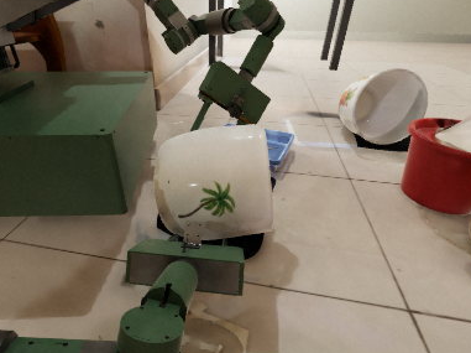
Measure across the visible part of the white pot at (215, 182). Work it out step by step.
True size ≈ 20.0 cm
Opposite edges: (154, 189), (270, 177)
Apparent size = √((270 − 154)² + (189 − 177)²) = 117 px
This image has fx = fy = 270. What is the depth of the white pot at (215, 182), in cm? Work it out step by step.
Distance from the camera = focal length × true size / apparent size = 270 × 20.0 / 117 = 46.2 cm
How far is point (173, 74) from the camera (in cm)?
145.9
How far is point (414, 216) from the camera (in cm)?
65.4
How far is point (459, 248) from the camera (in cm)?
56.8
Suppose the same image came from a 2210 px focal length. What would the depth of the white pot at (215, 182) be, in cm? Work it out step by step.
Distance from the camera = focal length × true size / apparent size = 2210 × 20.0 / 117 = 377.8 cm
